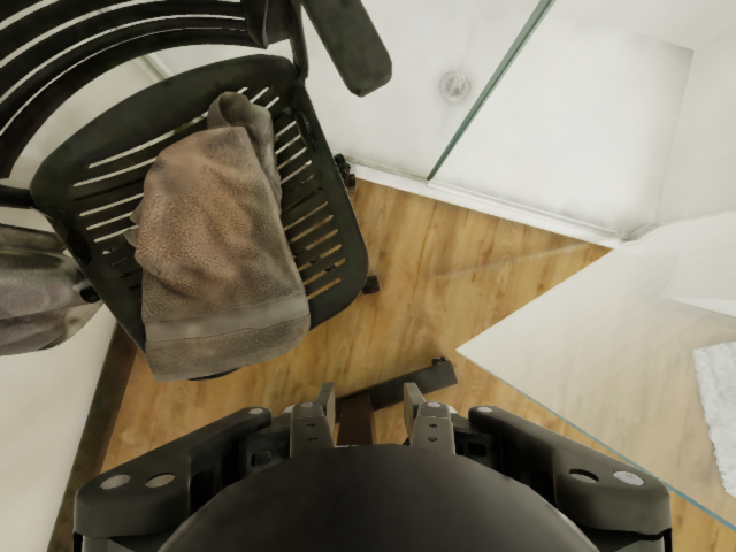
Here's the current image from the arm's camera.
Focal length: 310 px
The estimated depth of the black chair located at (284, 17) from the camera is 42 cm.
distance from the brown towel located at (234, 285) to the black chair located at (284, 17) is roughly 39 cm
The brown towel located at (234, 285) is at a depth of 51 cm.
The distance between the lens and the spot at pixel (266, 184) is 51 cm.
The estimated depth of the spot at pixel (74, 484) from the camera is 86 cm.
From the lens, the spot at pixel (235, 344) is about 50 cm away.
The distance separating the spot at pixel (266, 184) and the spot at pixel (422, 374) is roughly 69 cm.
